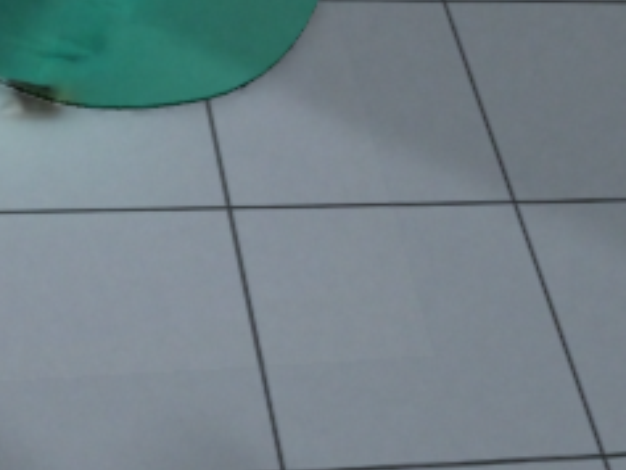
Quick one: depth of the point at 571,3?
1.76 metres.
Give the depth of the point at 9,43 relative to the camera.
1.55 metres.
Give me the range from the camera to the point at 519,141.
1.61 metres.
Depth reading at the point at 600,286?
1.50 metres.
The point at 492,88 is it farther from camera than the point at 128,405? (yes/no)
Yes.
